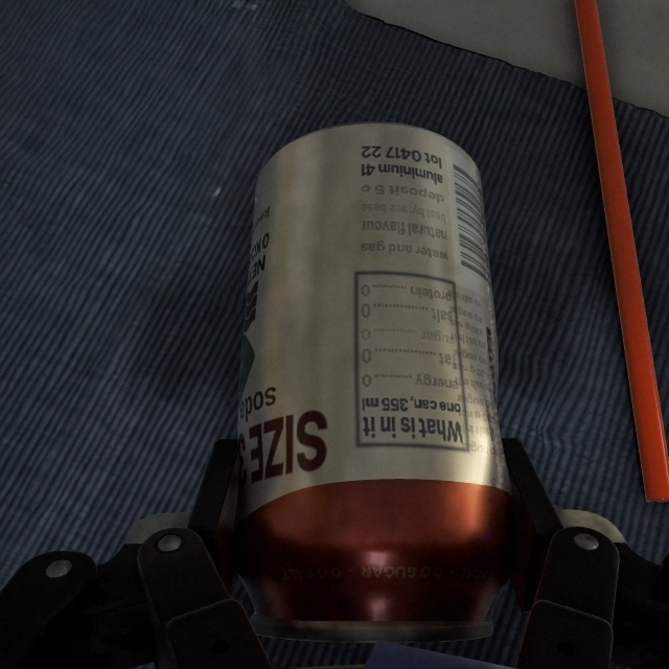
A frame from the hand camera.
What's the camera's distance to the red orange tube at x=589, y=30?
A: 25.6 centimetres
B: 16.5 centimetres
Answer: A
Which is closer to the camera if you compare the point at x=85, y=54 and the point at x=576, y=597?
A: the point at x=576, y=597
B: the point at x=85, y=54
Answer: A
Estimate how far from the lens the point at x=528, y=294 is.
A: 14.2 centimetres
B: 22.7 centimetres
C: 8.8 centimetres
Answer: B
